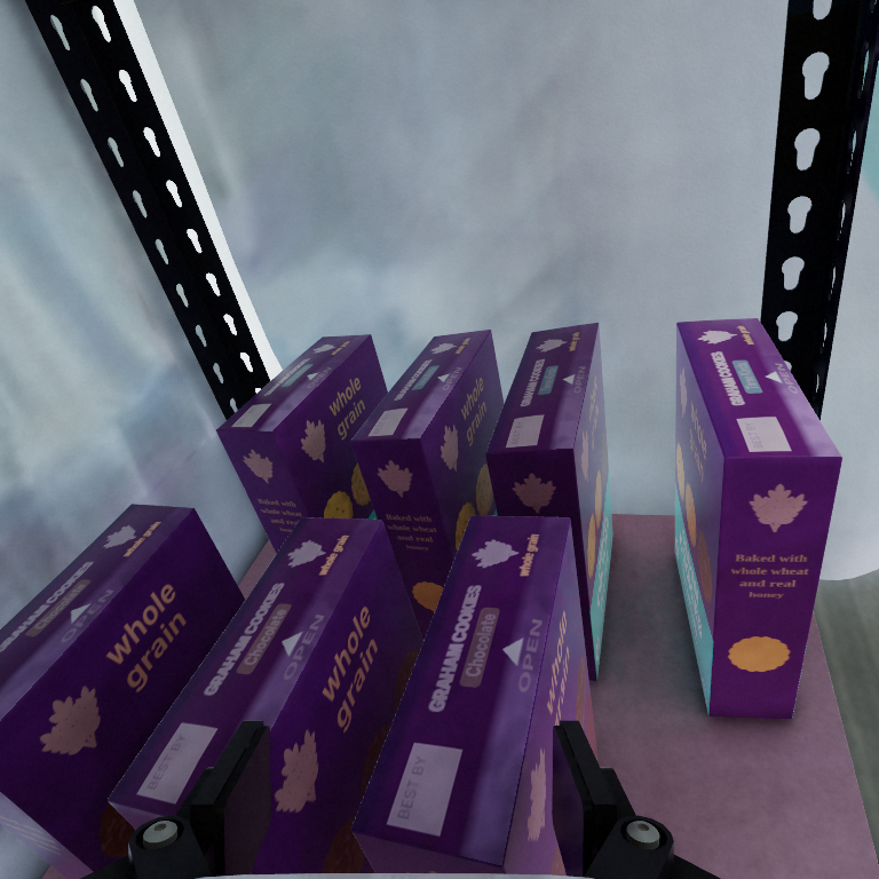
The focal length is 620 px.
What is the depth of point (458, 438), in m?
0.383
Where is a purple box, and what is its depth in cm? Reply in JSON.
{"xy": [730, 529], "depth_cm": 28.4}
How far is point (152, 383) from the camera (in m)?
0.485
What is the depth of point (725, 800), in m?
0.331
